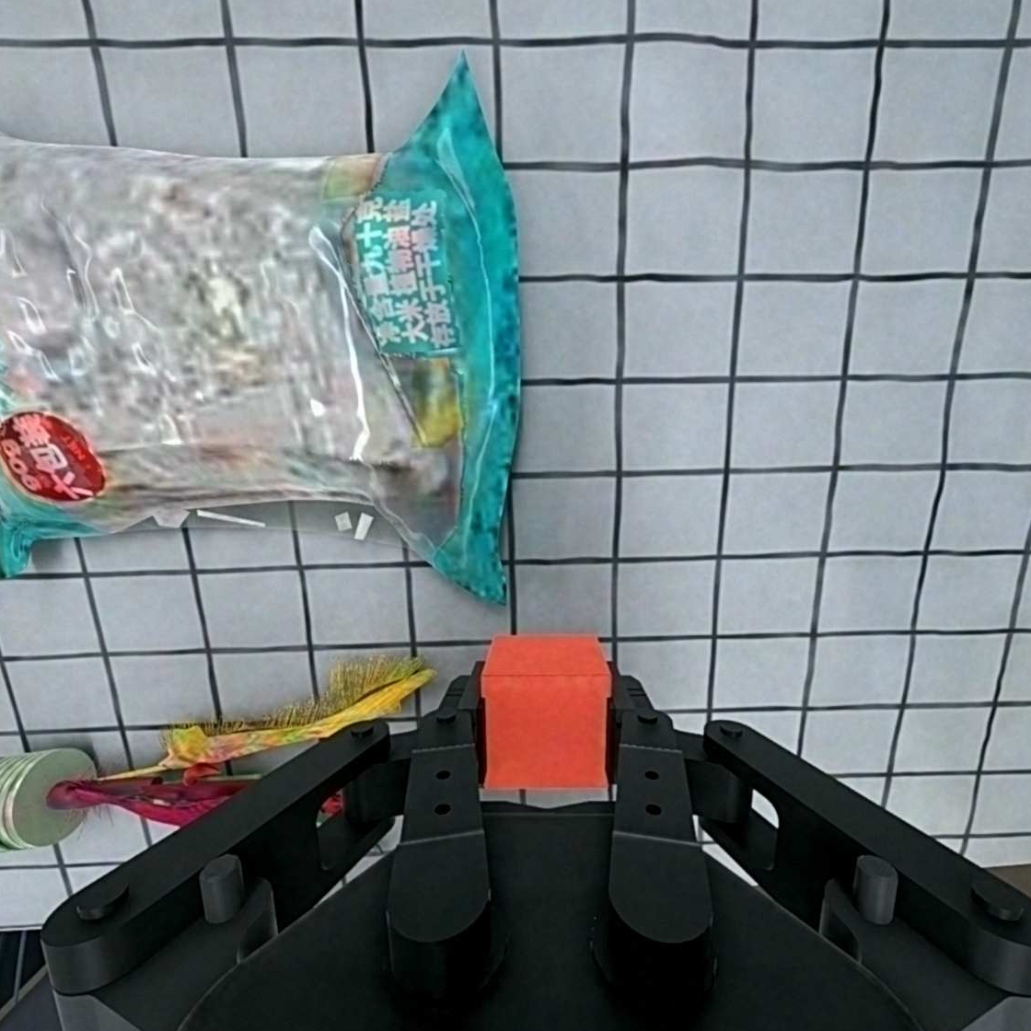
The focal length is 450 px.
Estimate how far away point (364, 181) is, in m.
0.146
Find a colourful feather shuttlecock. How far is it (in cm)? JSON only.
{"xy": [23, 787], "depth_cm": 18.7}
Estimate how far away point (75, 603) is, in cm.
20.5
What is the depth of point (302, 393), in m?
0.152
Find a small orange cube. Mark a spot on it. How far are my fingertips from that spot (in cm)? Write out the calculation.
Where the fingertips would meet: pixel (545, 697), depth ≈ 15.1 cm
Small orange cube: pixel (566, 748), depth ≈ 12.8 cm
Ahead = object depth − fingertip depth = 12.8 − 15.1 = -2.3 cm
Right of the fingertips ≈ 0.6 cm
Down from the fingertips ≈ 0.9 cm
Distance = √(ahead² + right² + down²) = √((-2.3)² + 0.6² + 0.9²) = 2.5 cm
